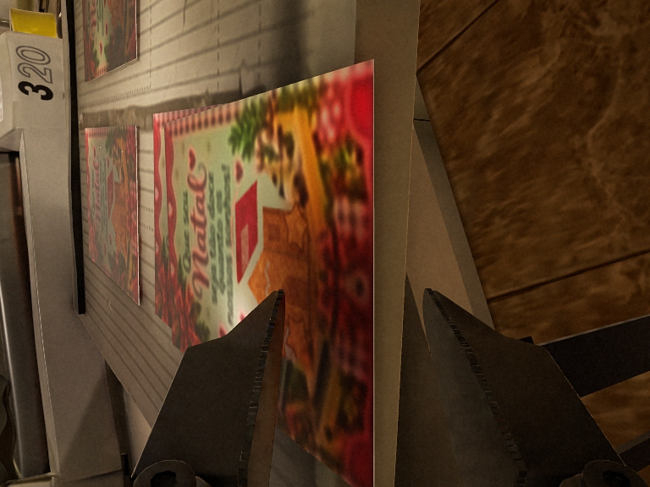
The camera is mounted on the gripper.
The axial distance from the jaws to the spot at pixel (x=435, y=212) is 8.0 cm.
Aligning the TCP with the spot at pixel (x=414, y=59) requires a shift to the right.
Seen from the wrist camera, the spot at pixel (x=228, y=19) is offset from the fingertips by 4.0 cm to the left.
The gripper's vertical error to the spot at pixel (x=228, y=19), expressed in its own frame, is 5.9 cm up.
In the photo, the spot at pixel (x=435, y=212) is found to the right of the gripper.
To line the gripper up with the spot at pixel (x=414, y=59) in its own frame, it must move 4.9 cm up.
